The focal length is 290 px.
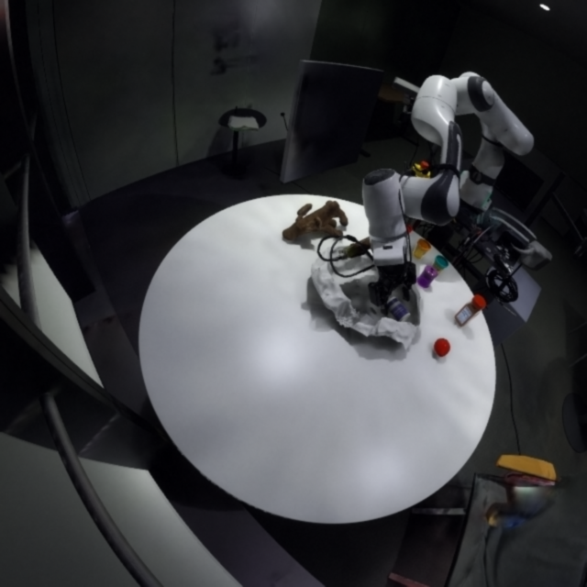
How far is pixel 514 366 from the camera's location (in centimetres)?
158.5

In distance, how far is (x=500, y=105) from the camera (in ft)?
2.030

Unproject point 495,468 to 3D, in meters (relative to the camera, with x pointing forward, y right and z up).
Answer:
(1.156, 1.139, -0.984)

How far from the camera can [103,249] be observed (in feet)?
5.368

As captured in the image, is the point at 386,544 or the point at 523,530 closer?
the point at 523,530

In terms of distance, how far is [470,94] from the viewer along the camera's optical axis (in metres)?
0.532

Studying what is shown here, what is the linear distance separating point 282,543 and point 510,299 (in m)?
1.409

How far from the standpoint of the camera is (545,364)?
64.28 inches

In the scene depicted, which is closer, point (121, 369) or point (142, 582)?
point (142, 582)

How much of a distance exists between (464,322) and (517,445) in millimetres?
1314

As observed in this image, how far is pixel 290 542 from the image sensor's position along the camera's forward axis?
89.9cm

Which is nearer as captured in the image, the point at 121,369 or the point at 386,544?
the point at 386,544

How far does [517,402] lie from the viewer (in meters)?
1.421

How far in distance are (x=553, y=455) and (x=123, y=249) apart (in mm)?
3221

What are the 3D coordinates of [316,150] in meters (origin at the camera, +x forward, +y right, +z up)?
(2.252, 0.197, 1.200)

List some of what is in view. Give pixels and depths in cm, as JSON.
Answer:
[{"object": "red lidded spice jar", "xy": [460, 316], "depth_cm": 75.2}, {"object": "brown plush animal", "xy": [301, 227], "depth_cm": 81.9}, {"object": "side table", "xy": [260, 119], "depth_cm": 201.8}]

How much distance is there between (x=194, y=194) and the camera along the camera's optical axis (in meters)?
2.077

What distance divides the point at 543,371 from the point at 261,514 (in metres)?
2.150
